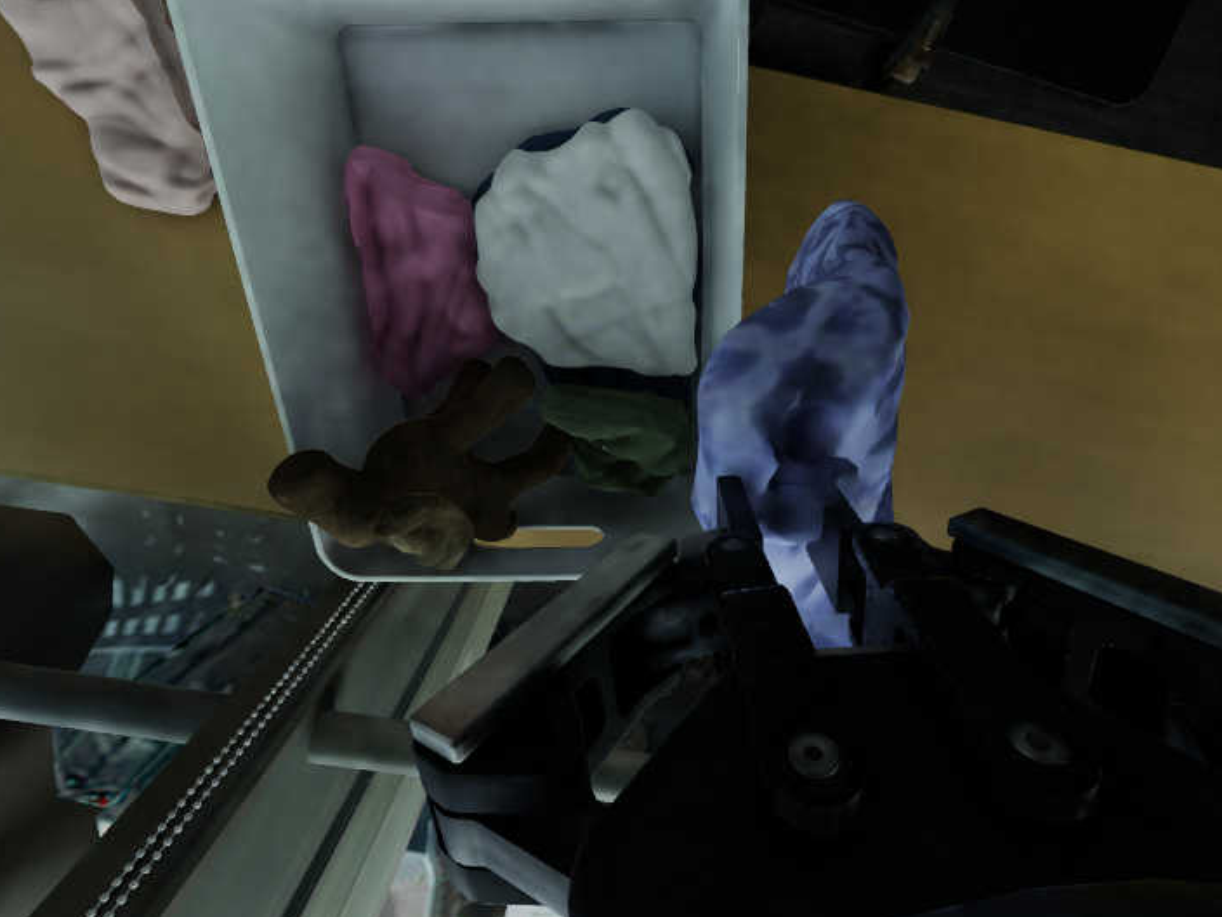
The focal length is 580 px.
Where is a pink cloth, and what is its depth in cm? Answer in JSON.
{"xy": [427, 233], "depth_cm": 41.7}
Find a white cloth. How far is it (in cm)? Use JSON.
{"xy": [580, 237], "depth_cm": 41.7}
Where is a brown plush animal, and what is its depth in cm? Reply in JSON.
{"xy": [419, 469], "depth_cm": 39.4}
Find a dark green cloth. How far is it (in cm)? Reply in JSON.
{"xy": [594, 426], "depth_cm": 42.1}
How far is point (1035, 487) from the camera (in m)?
0.562
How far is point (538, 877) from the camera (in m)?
0.073
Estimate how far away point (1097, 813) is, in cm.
6.5
